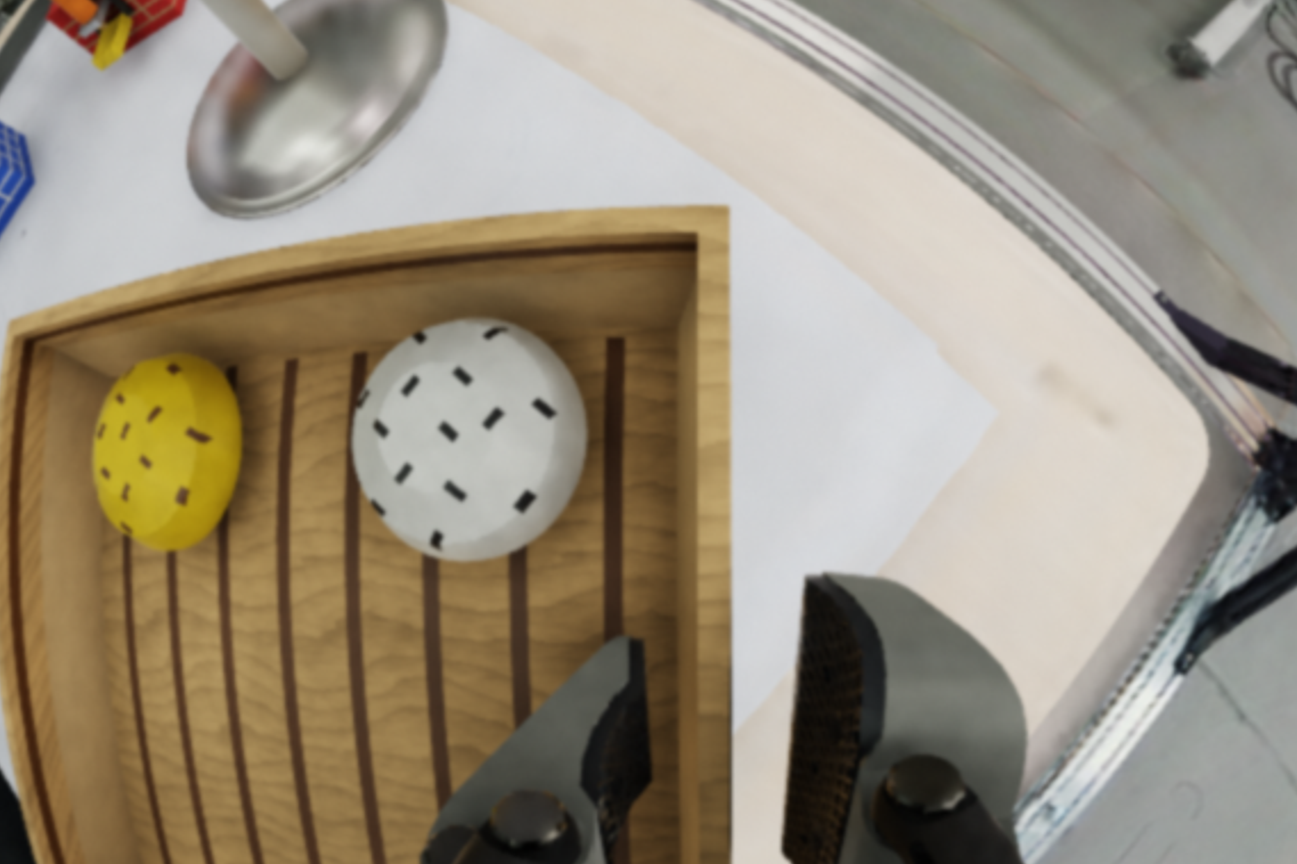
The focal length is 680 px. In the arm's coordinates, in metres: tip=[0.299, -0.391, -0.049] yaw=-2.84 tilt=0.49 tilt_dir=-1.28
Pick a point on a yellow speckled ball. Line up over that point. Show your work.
Yellow speckled ball: pixel (160, 461)
Going straight down, the gripper lands at: (719, 635)
Offset right in the picture ~ -0.120 m
Offset up in the picture ~ 0.035 m
Picture right, in the arm's axes = (cos(yaw), sin(yaw)) = (cos(-2.84), sin(-2.84)) = (-0.955, -0.297)
Picture up, in the arm's axes = (-sin(yaw), cos(yaw)) = (0.297, -0.955)
Move = offset right * picture right + offset up * picture up = -0.120 * (-0.955, -0.297) + 0.035 * (0.297, -0.955) = (0.125, 0.002) m
Goal = tip + move = (0.299, -0.391) + (0.125, 0.002) = (0.424, -0.389) m
Distance to move = sqrt(0.125**2 + 0.002**2) = 0.125 m
Lined up before the move (within 0.02 m)? 0.125 >= 0.02, so no
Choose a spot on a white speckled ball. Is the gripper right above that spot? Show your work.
White speckled ball: pixel (454, 425)
Going straight down, the gripper lands at: (719, 635)
Offset right in the picture ~ -0.045 m
Offset up in the picture ~ 0.039 m
Picture right, in the arm's axes = (cos(yaw), sin(yaw)) = (cos(-2.84), sin(-2.84)) = (-0.955, -0.297)
Picture up, in the arm's axes = (-sin(yaw), cos(yaw)) = (0.297, -0.955)
Move = offset right * picture right + offset up * picture up = -0.045 * (-0.955, -0.297) + 0.039 * (0.297, -0.955) = (0.055, -0.024) m
Goal = tip + move = (0.299, -0.391) + (0.055, -0.024) = (0.354, -0.415) m
Distance to move = sqrt(0.055**2 + (-0.024)**2) = 0.060 m
Lined up (within 0.02 m)? 0.060 >= 0.02, so no
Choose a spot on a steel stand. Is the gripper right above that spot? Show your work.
Steel stand: pixel (347, 69)
Going straight down, the gripper lands at: (719, 635)
Offset right in the picture ~ -0.160 m
Offset up in the picture ~ 0.218 m
Picture right, in the arm's axes = (cos(yaw), sin(yaw)) = (cos(-2.84), sin(-2.84)) = (-0.955, -0.297)
Picture up, in the arm's axes = (-sin(yaw), cos(yaw)) = (0.297, -0.955)
Move = offset right * picture right + offset up * picture up = -0.160 * (-0.955, -0.297) + 0.218 * (0.297, -0.955) = (0.218, -0.161) m
Goal = tip + move = (0.299, -0.391) + (0.218, -0.161) = (0.517, -0.552) m
Distance to move = sqrt(0.218**2 + (-0.161)**2) = 0.271 m
Lined up (within 0.02 m)? 0.271 >= 0.02, so no
